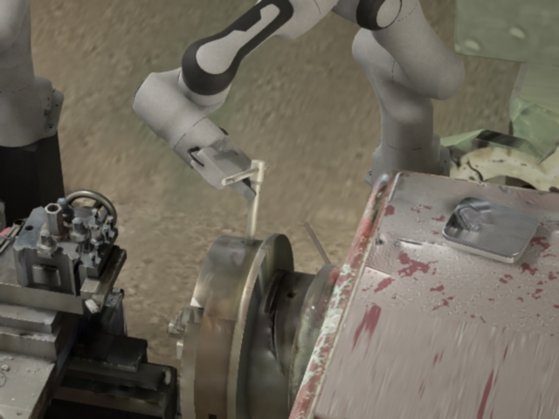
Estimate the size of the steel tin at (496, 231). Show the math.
True span ≈ 15.1 cm
Edge pixels: (449, 218), (529, 241)
Apparent span = √((529 - 449)² + (241 - 218)²) = 83 px
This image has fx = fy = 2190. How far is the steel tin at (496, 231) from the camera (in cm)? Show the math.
Depth = focal length · true span / apparent span = 2190 · 15.1 / 83 = 398.4 cm
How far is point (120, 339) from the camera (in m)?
4.42
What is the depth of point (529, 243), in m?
3.90
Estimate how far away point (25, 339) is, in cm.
427.7
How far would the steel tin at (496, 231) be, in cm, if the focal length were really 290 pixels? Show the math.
Depth = focal length · true span / apparent span = 290 · 15.1 / 83 = 52.8 cm
